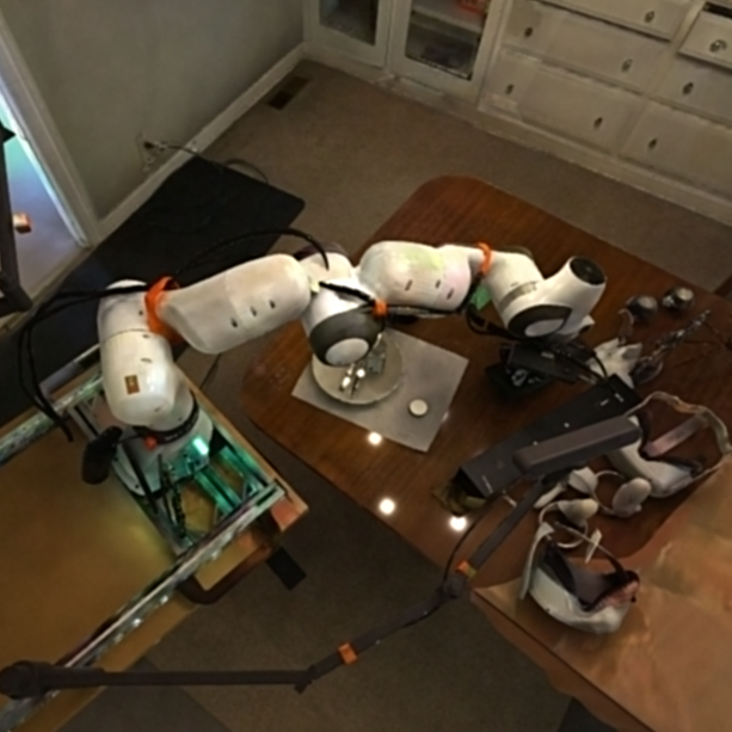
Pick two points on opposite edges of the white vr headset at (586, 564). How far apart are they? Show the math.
True size ≈ 18.6 cm
Edge pixels: (567, 623), (598, 529)
Apparent size = √((598 - 567)² + (623 - 529)²) = 99 px
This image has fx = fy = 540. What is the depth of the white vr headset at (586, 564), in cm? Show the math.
Depth = focal length · true size / apparent size = 540 · 18.6 / 99 = 101.5 cm
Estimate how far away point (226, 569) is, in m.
1.090
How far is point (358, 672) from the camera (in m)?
1.752
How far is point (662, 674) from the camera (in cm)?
101.7
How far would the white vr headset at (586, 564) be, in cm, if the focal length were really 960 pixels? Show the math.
Depth = focal length · true size / apparent size = 960 · 18.6 / 99 = 180.4 cm
